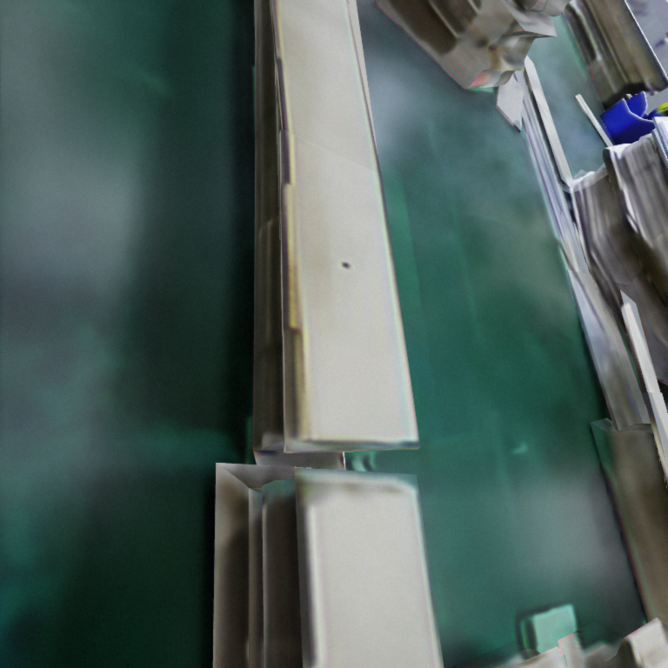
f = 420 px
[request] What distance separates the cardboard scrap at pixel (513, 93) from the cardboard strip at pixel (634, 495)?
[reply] 55.0 cm
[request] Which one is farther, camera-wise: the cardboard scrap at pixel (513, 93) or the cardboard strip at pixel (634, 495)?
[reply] The cardboard scrap
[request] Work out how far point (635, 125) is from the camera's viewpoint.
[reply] 90.6 cm
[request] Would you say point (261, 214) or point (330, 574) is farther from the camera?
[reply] Point (261, 214)
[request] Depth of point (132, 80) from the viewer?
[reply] 22.8 cm
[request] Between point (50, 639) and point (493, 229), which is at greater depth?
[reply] Point (493, 229)
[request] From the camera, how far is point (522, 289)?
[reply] 41.4 cm
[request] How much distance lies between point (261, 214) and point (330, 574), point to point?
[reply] 17.7 cm
